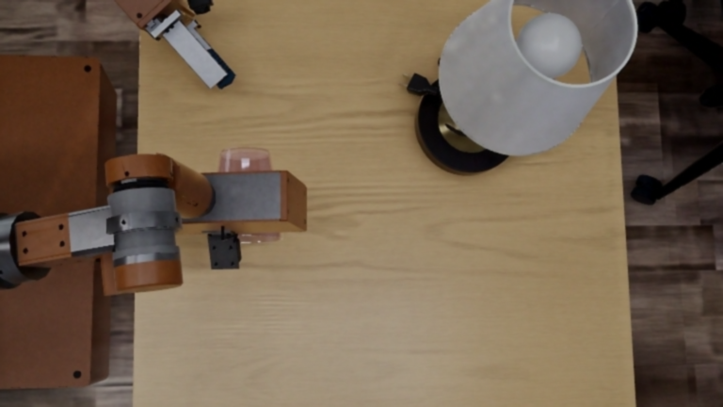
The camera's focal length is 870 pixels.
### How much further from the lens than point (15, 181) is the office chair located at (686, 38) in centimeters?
40.8

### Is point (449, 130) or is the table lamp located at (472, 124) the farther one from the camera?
point (449, 130)

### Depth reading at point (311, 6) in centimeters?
109.4

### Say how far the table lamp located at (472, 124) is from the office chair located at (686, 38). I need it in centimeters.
120.8

